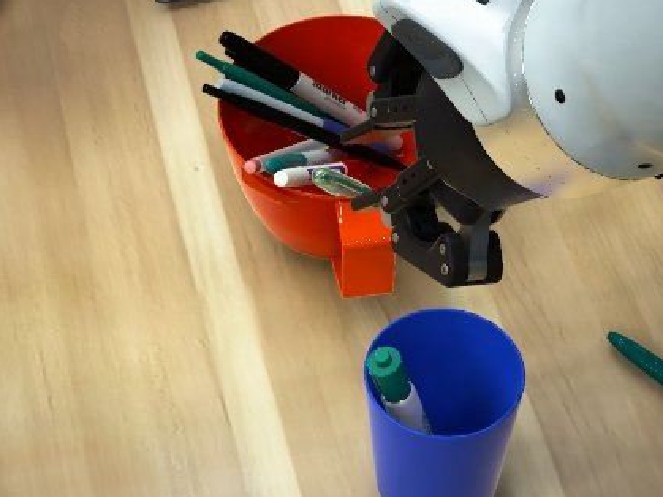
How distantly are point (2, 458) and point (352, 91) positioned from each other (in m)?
0.299

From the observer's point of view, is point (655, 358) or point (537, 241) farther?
point (537, 241)

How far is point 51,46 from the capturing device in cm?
121.2

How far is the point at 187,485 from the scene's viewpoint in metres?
1.011

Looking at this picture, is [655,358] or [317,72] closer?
[655,358]

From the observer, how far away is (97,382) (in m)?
1.052

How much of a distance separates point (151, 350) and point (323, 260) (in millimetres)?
112

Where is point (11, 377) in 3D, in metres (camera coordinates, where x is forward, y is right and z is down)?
(1.054, -0.171, 0.069)

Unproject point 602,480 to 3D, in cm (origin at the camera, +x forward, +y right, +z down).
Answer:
(101.3, 13.9, 11.9)

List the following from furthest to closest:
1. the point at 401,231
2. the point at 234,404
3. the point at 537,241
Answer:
the point at 537,241
the point at 234,404
the point at 401,231

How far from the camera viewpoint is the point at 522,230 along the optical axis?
1.119 meters

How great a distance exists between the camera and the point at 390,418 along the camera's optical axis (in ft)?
3.019

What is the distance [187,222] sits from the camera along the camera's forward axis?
1123 millimetres

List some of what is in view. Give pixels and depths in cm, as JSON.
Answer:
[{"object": "marker", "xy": [331, 98], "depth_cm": 111.2}, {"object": "black pen", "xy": [320, 136], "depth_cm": 110.1}]

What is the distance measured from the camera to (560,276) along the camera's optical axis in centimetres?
109.8

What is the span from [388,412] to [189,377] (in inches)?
5.96

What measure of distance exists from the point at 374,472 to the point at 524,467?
0.255 feet

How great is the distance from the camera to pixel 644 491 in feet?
3.309
